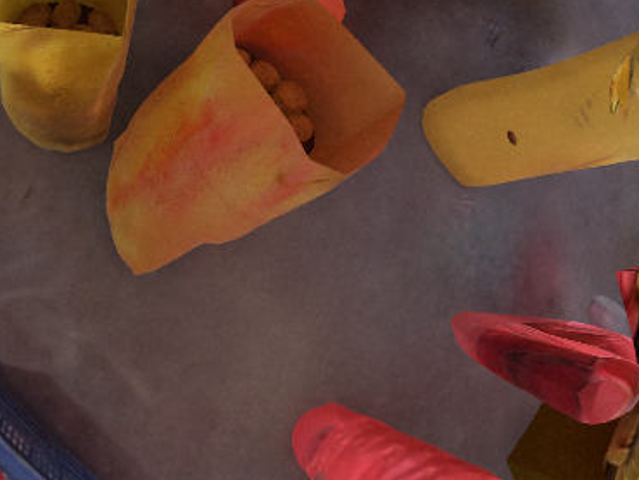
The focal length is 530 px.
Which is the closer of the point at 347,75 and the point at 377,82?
the point at 377,82

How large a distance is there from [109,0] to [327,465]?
105.0cm

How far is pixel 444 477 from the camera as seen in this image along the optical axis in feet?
3.07

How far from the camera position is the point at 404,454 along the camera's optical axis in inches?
40.95

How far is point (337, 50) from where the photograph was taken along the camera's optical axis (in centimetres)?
70.7

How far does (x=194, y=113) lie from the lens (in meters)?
0.68

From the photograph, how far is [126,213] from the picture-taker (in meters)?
0.94

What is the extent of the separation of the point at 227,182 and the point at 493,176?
0.97 metres

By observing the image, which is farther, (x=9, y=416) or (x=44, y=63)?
(x=9, y=416)

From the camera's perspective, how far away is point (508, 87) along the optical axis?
4.022 feet

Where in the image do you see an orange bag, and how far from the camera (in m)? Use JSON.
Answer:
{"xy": [318, 118], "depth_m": 0.992}

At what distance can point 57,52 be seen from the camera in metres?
0.53

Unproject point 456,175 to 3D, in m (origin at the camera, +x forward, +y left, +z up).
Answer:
(1.544, -0.416, 0.192)

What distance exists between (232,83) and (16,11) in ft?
1.58

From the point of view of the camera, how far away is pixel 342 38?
25.81 inches

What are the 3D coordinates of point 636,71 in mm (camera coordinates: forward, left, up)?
(885, -641, 326)

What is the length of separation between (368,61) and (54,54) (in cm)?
39.6

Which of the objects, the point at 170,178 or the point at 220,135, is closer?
the point at 220,135
